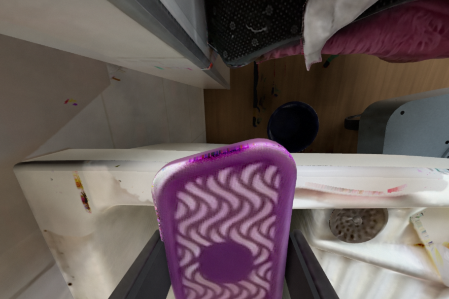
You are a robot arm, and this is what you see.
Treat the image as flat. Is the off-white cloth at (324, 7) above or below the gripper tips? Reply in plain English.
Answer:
In the image, the off-white cloth at (324, 7) is above the gripper tips.
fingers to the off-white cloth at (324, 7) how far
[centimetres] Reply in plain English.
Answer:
Straight-line range from the fingertips to the off-white cloth: 25.0 cm.
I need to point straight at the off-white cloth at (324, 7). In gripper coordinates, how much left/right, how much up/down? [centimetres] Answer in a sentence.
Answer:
The sideways and vertical offset from the gripper's axis to the off-white cloth at (324, 7) is 9.5 cm to the right and 16.8 cm up.
